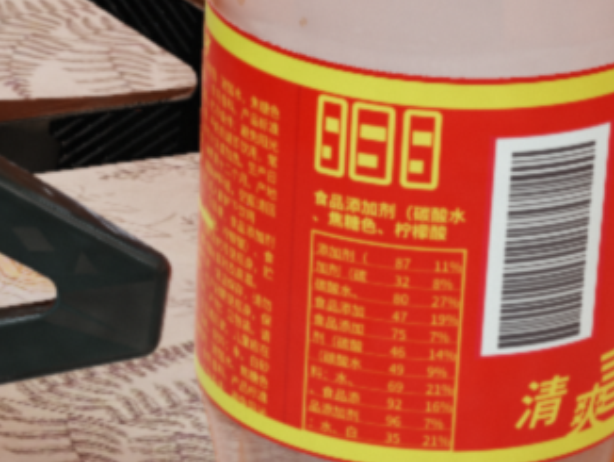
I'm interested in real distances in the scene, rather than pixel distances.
**What is the direct line distance between the point at (481,293) and the point at (355,159)?**
approximately 2.7 centimeters

**depth from camera for the point at (481,293)**
approximately 48.8 centimeters

**Along the viewing direction, how far away is the point at (355,159)?**
approximately 48.2 centimeters

**Depth of the point at (251,268) from the viewer?**
approximately 50.0 centimeters

**Determine whether the point at (356,149) is located at a distance greater than 20 centimeters from the camera.**
yes

**How far into the scene is the point at (153,287), counting from the camera?**
approximately 47.3 centimeters

